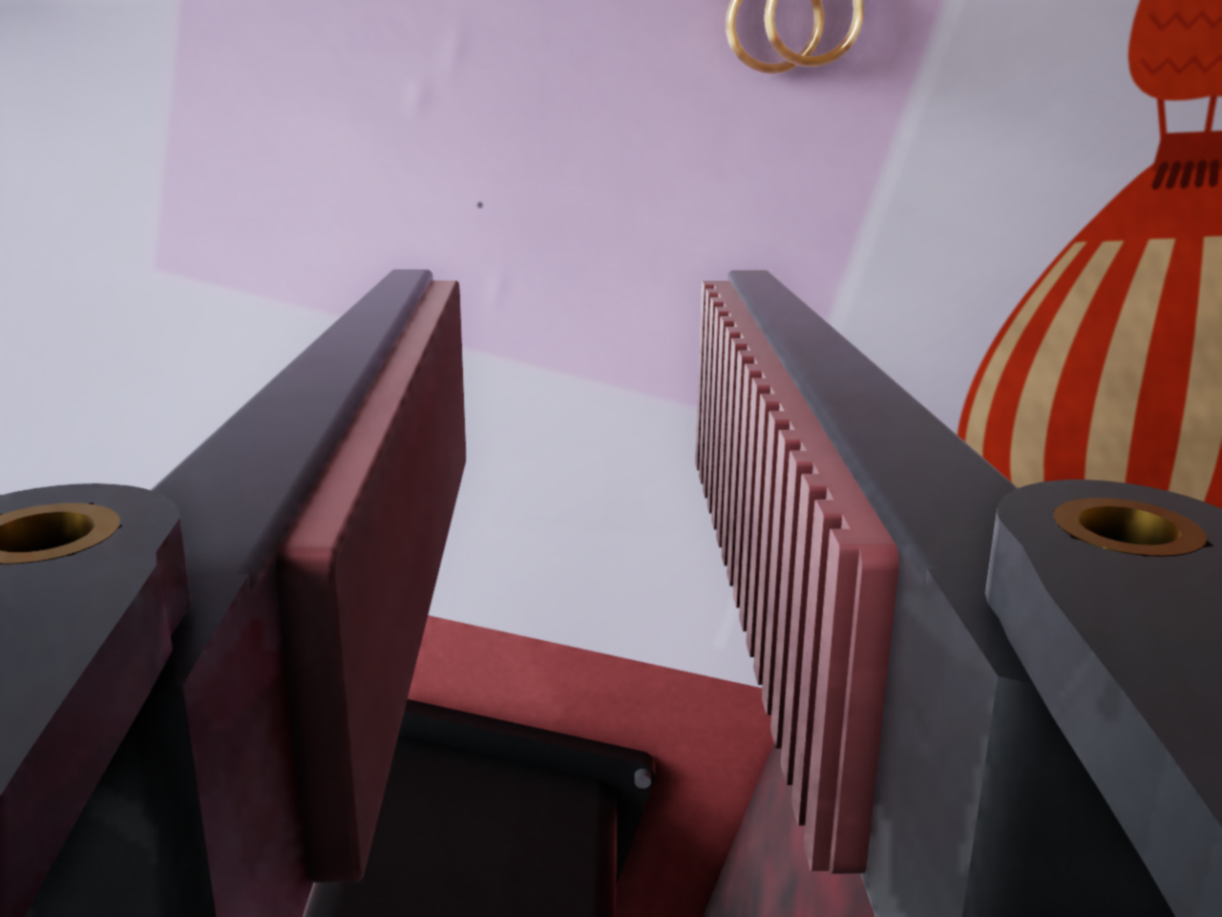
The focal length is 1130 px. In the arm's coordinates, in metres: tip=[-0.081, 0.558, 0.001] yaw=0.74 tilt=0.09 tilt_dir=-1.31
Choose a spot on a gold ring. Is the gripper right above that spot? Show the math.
Gold ring: at (760, 66)
Going straight down, the gripper lands at: (590, 275)
Error right in the picture ≈ 0.021 m
Error up in the picture ≈ 0.029 m
Picture right, in the arm's axes = (cos(yaw), sin(yaw)) = (cos(0.74), sin(0.74)) = (0.738, 0.674)
Picture up, in the arm's axes = (-sin(yaw), cos(yaw)) = (-0.674, 0.738)
Move = error right × picture right + error up × picture up = 0.021 × (0.738, 0.674) + 0.029 × (-0.674, 0.738) = (-0.004, 0.036) m
New position = tip + move = (-0.081, 0.558) + (-0.004, 0.036) = (-0.085, 0.594) m
Length of the move = √((-0.004)² + 0.036²) = 0.036 m
Lined up (within 0.02 m)? 0.036 ≥ 0.02, so no
